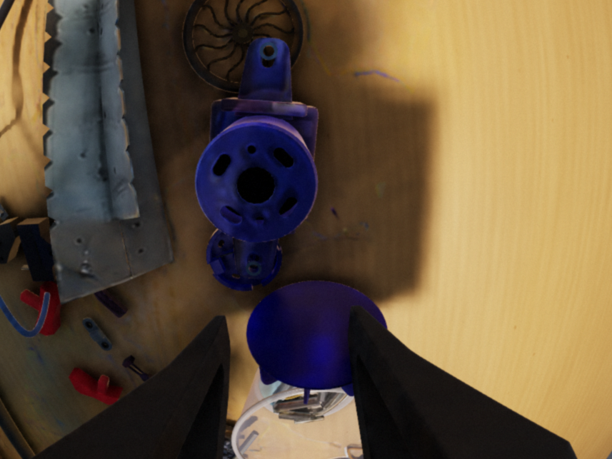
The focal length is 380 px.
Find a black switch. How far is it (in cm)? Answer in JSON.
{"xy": [1, 237], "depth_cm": 12.8}
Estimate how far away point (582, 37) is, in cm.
11.4
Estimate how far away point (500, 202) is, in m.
0.137
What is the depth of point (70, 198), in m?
0.107
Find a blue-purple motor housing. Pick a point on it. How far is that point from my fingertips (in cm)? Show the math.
Where the fingertips would meet: at (287, 327), depth ≈ 11.2 cm
Blue-purple motor housing: at (257, 132), depth ≈ 8.3 cm
Forward = object depth − fingertip depth = 8.3 − 11.2 = -2.9 cm
Right of the fingertips ≈ -0.7 cm
Down from the fingertips ≈ -5.3 cm
Distance = √(forward² + right² + down²) = √((-2.9)² + (-0.7)² + (-5.3)²) = 6.1 cm
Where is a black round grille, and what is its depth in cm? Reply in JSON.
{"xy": [246, 34], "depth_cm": 11.5}
